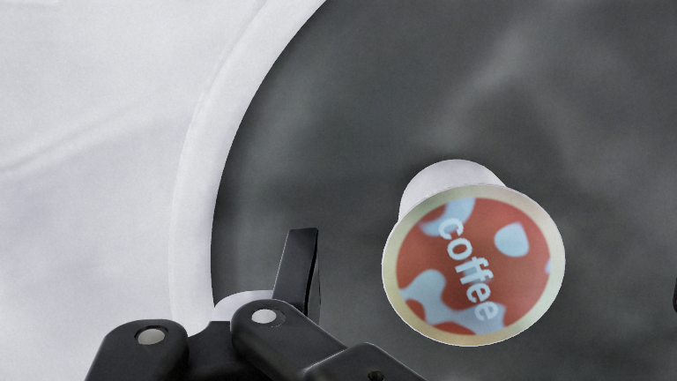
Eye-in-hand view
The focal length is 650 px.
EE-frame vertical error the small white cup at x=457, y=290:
0.019 m down
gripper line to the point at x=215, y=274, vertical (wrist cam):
0.040 m down
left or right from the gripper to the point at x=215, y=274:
Left
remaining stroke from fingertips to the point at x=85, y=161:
0.223 m
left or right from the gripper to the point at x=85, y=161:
Left
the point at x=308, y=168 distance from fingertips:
0.073 m
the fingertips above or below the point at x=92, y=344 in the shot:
Above
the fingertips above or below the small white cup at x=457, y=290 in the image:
Above
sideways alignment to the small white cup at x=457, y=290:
0.006 m to the left
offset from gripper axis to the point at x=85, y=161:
0.208 m to the left; 0.056 m down
